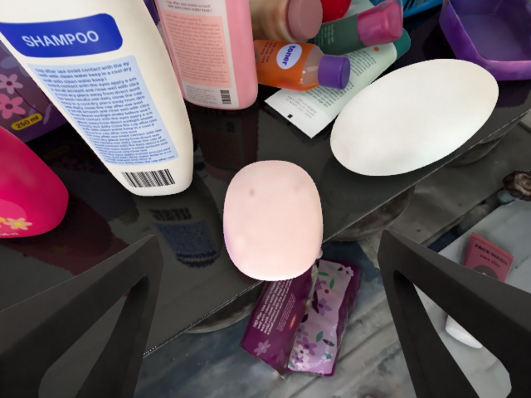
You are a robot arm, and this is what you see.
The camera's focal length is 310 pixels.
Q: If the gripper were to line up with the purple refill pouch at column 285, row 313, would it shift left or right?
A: right
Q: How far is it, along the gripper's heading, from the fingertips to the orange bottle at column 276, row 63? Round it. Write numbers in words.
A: nineteen centimetres
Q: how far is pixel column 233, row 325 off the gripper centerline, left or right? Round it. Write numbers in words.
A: five centimetres left
